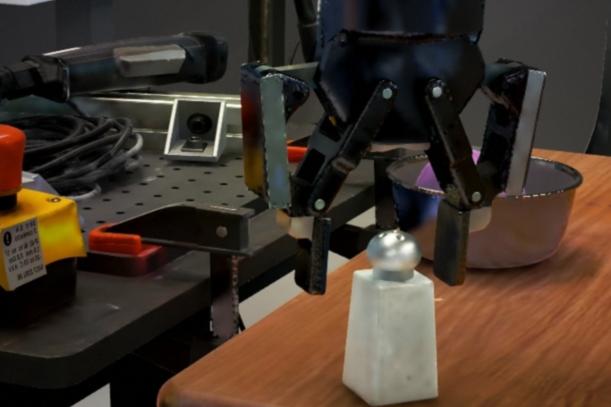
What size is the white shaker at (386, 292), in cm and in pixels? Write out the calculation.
Real size ~ 8.0 cm
Edges: (384, 231), (391, 404)
Size in the image = sqrt((391 - 384)**2 + (404 - 231)**2) = 173 px
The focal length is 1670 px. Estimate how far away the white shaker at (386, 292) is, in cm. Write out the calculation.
Distance from the camera = focal length * real size / size in the image = 1670 * 8.0 / 173 = 77.2 cm
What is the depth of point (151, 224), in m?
1.006
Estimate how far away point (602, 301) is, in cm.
93.8
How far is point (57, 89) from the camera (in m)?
1.215
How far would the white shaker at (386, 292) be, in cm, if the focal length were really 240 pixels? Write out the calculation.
Distance from the camera = focal length * real size / size in the image = 240 * 8.0 / 173 = 11.1 cm
